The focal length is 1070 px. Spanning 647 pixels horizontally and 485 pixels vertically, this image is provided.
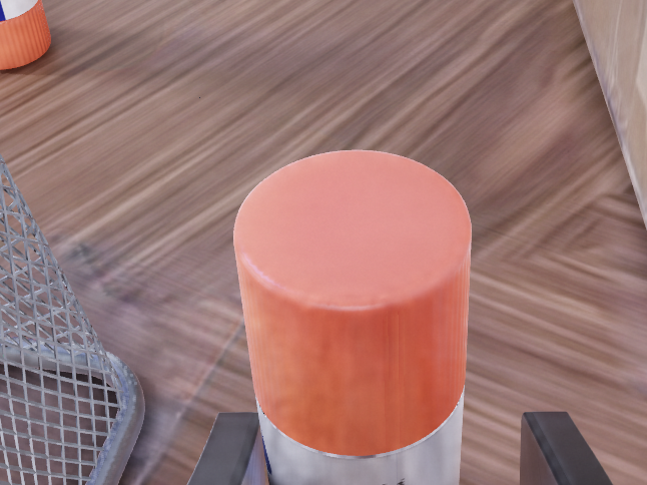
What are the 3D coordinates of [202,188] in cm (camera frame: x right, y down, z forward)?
(-3.2, -1.4, 29.0)

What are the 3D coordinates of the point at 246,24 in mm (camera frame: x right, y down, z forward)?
(-25, -71, 351)

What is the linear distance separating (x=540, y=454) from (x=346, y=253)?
1.87 inches

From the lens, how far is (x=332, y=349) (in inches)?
4.48

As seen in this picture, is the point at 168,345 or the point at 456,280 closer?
the point at 456,280

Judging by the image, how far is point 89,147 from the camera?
1.004ft

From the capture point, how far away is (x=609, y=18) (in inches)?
11.67

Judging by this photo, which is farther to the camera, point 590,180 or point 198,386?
point 590,180

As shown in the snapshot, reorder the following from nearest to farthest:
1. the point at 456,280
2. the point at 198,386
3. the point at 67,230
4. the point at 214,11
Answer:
the point at 456,280 → the point at 198,386 → the point at 67,230 → the point at 214,11

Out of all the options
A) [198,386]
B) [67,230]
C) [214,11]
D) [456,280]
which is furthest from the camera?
[214,11]

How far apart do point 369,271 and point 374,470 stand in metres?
0.029

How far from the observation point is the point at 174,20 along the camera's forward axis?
1.165 ft

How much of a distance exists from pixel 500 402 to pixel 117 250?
105 mm

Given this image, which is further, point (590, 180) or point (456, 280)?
point (590, 180)

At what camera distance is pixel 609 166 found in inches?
11.34

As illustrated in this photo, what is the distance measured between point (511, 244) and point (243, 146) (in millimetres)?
82

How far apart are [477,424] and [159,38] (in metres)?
0.180

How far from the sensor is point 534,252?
26.5cm

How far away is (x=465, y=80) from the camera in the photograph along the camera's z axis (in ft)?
1.054

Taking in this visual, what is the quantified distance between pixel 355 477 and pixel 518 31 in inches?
9.41

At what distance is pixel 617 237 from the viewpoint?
0.267 meters

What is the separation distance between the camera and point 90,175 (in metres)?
0.297

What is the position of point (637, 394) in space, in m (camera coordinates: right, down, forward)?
(0.068, 0.033, 0.230)
